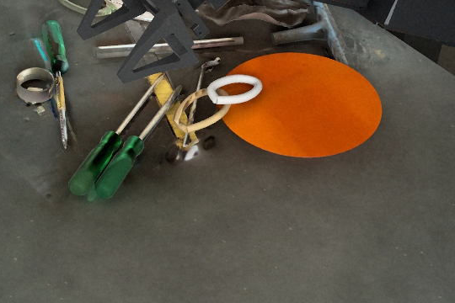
<question>How far away does the ring spanner at (x=218, y=59) sit from the point where this was shot? I need it in metres.</question>
<answer>~1.54m</answer>
<question>The ring spanner at (x=218, y=59) is how far from the tape ring at (x=29, y=95)? I need it in metres.</question>
<answer>~0.25m</answer>
<question>More than 0.022m wide: is that true of the tape ring at (x=29, y=95)?</question>
<answer>Yes</answer>
